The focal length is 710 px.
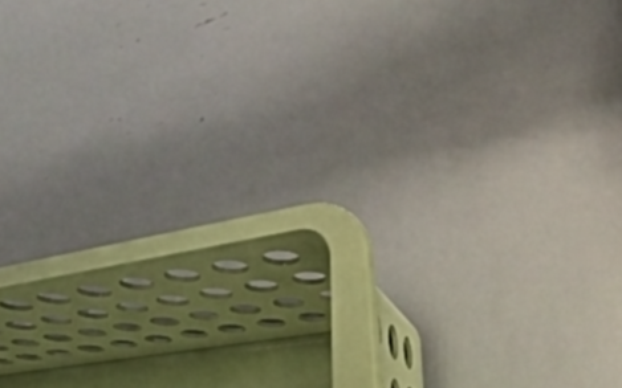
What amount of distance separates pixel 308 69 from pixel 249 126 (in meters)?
0.033

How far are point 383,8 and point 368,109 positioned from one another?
0.044 m

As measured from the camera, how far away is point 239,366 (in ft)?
0.809

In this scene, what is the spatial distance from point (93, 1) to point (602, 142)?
26.1cm

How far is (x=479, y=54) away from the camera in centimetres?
25.7

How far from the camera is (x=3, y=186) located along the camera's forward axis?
0.350 metres

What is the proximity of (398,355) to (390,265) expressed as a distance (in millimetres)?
54

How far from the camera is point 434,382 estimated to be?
218 mm

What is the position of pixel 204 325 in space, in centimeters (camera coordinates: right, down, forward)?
(-3.4, 4.3, 22.8)

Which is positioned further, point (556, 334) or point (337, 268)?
point (556, 334)

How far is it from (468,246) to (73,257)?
4.78 inches

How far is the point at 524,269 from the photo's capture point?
21.9 centimetres

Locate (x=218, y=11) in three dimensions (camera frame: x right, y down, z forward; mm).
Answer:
(-40, -80, 327)

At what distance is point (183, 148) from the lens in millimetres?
306

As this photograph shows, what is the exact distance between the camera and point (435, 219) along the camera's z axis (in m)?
0.239

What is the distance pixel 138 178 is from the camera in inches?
12.26

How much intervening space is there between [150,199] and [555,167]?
16.5cm

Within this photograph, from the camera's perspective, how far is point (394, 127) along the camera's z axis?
261 mm

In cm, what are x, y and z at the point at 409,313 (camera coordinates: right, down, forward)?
(3.3, 4.0, 23.1)
